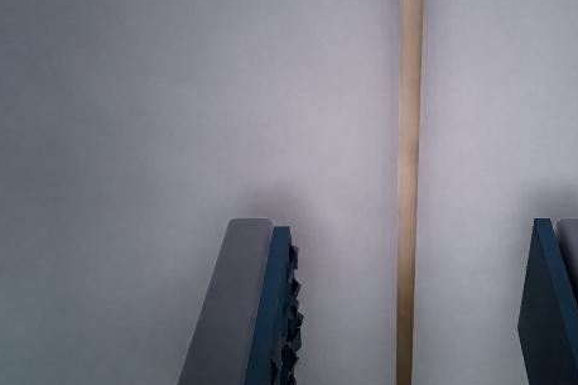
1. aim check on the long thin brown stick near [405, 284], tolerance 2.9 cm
yes
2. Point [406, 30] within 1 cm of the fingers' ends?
no
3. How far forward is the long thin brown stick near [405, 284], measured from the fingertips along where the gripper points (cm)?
around 1.1 cm
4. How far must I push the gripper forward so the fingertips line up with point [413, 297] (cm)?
around 1.2 cm
